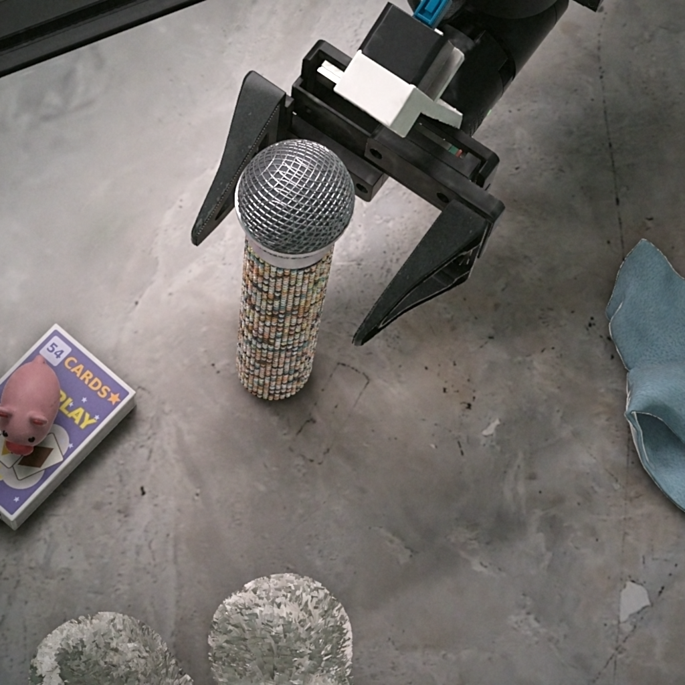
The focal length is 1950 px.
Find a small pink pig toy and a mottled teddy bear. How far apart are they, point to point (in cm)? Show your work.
Small pink pig toy: at (33, 396), depth ≈ 93.1 cm
Mottled teddy bear: at (271, 650), depth ≈ 87.2 cm
Gap across the image ≈ 16.1 cm
Depth gap = 93.1 - 87.2 = 5.9 cm
Straight-line distance = √(gap across the image² + depth gap²) = √(16.1² + 5.9²) = 17.1 cm
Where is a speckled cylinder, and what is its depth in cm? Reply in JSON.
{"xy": [292, 221], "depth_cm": 77.3}
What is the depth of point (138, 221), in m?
1.018
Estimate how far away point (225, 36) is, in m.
1.058
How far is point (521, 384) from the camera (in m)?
1.004
